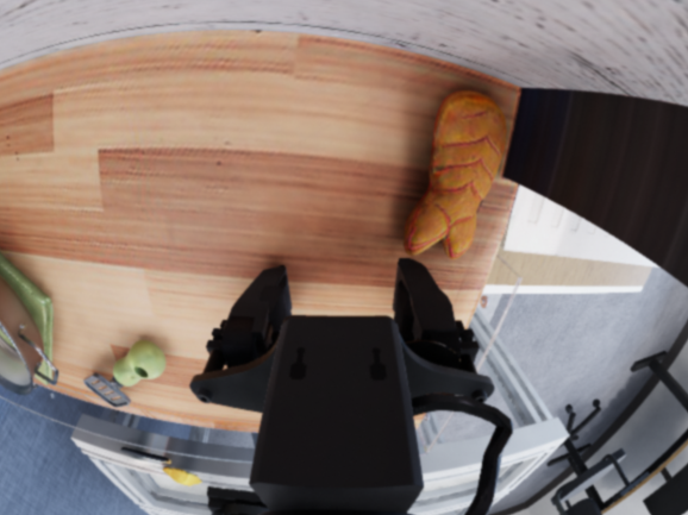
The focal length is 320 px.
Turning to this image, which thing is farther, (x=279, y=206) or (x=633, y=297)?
(x=633, y=297)

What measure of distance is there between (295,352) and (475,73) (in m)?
0.129

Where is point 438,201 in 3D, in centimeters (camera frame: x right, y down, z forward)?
(3.8, -2.2, 12.2)

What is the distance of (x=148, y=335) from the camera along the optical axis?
0.157m

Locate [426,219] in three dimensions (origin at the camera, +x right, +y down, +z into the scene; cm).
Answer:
(3.4, -1.6, 12.6)

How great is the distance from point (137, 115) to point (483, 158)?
5.66 inches

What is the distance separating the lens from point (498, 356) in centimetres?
50.6

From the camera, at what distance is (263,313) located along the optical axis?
0.362 feet

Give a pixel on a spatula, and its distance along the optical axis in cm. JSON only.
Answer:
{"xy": [125, 372], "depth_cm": 14.9}

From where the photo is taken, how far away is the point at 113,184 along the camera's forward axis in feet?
0.382

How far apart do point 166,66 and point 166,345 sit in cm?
14.9

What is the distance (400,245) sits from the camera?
14.7cm

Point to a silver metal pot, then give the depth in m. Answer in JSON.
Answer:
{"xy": [19, 375], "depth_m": 0.137}

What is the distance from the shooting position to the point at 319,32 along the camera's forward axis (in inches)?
3.80

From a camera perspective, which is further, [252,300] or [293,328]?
[252,300]

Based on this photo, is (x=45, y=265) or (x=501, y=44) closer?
(x=501, y=44)

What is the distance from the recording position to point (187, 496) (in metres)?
0.358

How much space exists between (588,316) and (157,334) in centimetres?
146.9

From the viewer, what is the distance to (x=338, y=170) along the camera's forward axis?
12.8 cm
